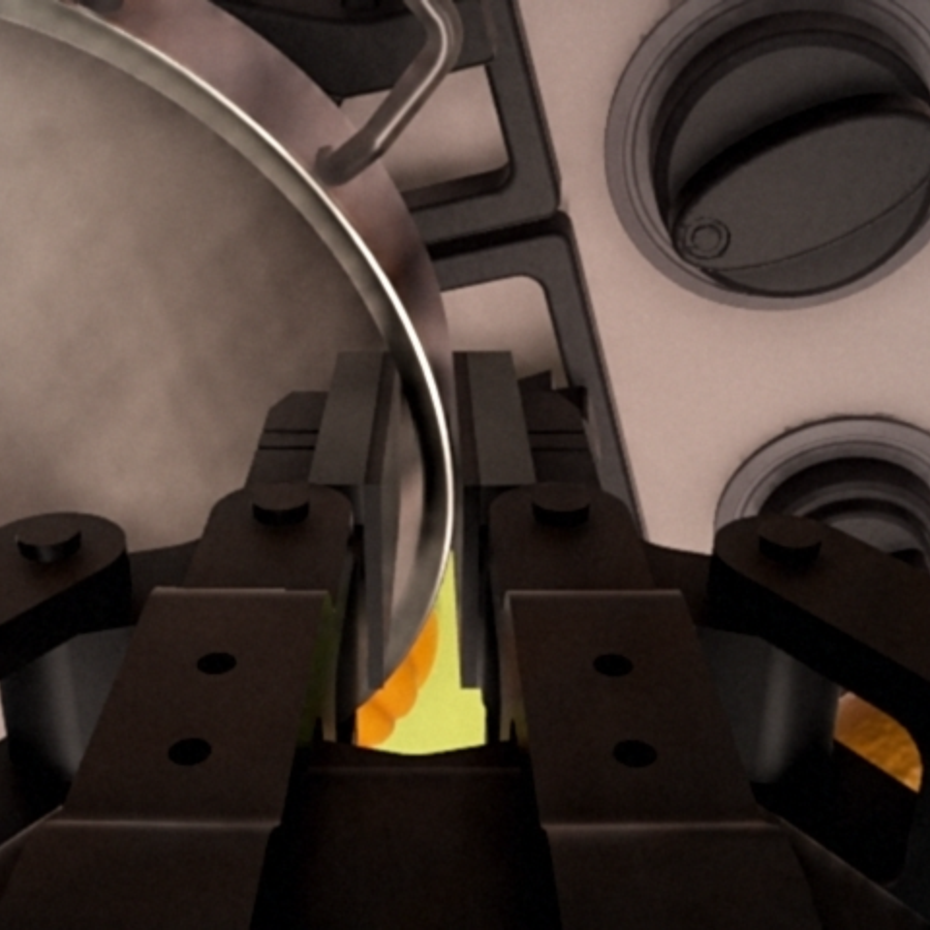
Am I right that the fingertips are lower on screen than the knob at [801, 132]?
Yes
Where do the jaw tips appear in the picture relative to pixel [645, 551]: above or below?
Above
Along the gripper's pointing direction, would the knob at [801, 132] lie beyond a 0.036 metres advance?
Yes
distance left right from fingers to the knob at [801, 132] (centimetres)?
5.8 centimetres right
